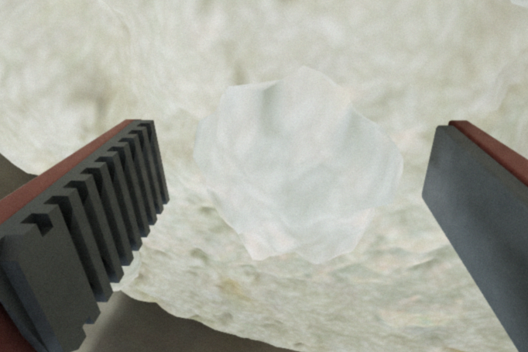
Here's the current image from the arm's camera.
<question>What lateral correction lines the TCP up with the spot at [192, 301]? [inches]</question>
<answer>2.1 inches left</answer>
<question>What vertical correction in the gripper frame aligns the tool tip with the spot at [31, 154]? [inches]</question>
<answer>0.6 inches down</answer>
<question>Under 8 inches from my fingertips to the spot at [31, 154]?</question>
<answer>Yes</answer>
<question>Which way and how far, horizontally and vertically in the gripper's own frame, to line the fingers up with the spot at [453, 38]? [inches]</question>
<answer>1.3 inches right / 1.0 inches up</answer>
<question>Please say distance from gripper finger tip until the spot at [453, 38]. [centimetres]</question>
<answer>Roughly 4.1 centimetres</answer>
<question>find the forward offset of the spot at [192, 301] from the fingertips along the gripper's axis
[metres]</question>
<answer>Roughly 0.054 metres</answer>
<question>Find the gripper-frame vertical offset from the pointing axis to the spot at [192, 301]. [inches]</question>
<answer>4.3 inches down</answer>
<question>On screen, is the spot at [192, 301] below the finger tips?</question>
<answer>Yes</answer>
